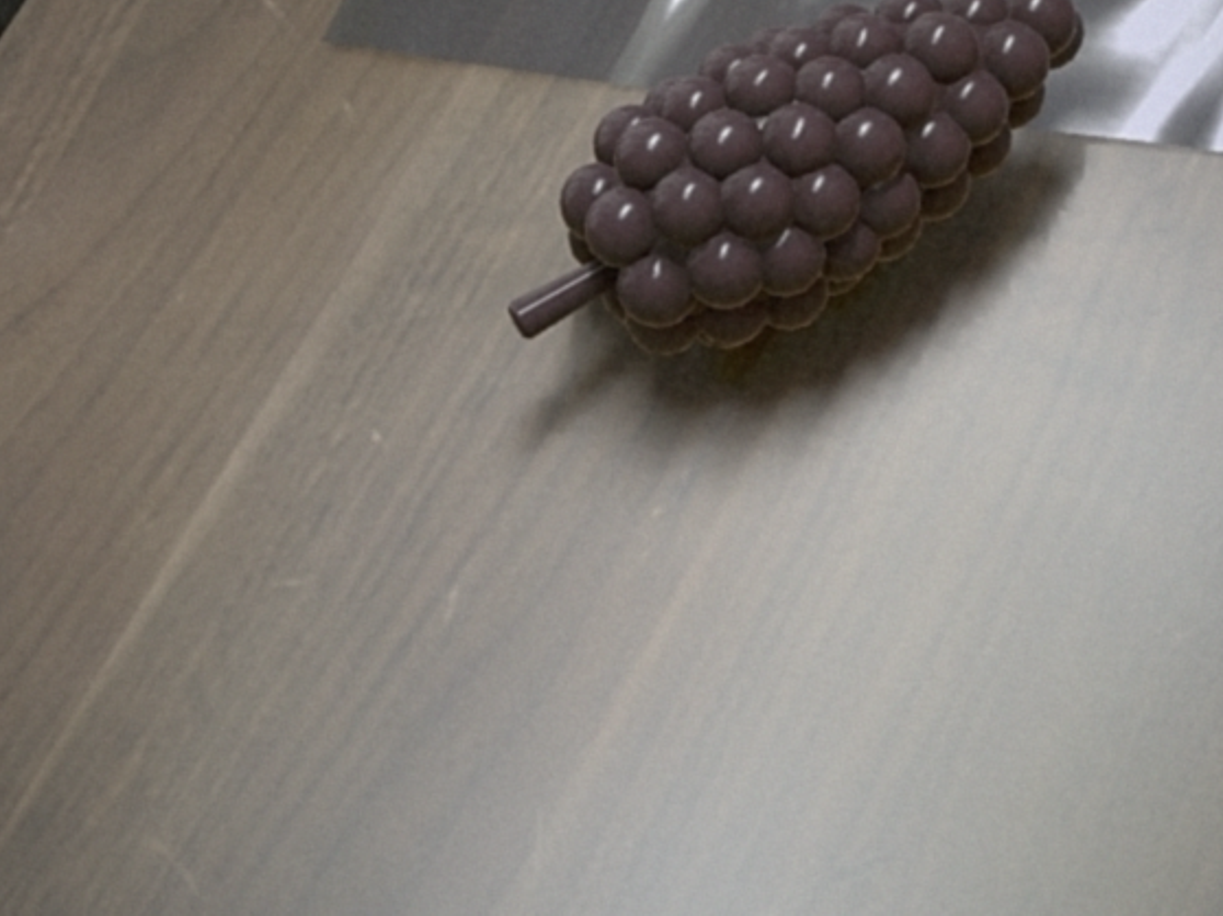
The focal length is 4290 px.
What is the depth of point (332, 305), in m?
0.99
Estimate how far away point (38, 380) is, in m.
0.99
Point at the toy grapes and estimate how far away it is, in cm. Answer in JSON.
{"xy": [895, 134], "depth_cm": 93.5}
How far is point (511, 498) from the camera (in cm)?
96.0
